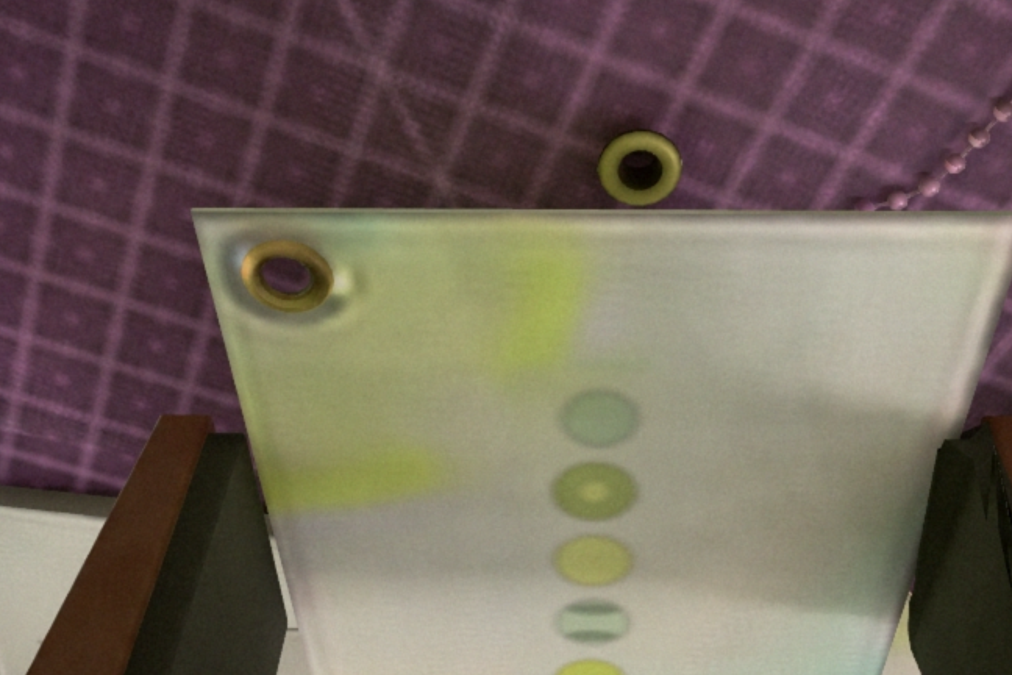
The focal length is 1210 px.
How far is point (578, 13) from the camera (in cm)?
12.3
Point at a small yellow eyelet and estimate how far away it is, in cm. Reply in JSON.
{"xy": [628, 192], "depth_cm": 13.0}
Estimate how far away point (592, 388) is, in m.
0.097
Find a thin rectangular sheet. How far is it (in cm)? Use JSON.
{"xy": [602, 542], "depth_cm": 11.0}
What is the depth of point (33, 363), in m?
0.151
